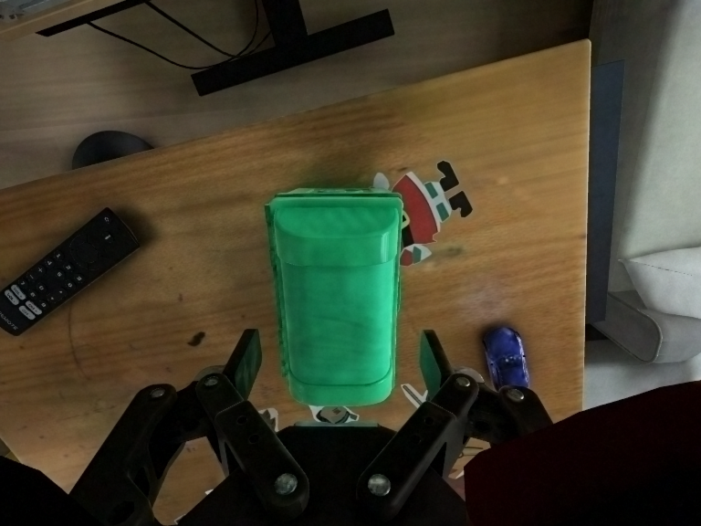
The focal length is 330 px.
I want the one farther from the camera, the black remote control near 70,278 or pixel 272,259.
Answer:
the black remote control near 70,278
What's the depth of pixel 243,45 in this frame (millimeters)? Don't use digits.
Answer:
one thousand thirty millimetres
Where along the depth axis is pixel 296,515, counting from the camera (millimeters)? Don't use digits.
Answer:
eighty-four millimetres
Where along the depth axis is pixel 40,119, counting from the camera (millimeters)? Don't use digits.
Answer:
one thousand one hundred four millimetres
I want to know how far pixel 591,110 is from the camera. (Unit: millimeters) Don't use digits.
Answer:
seven hundred one millimetres
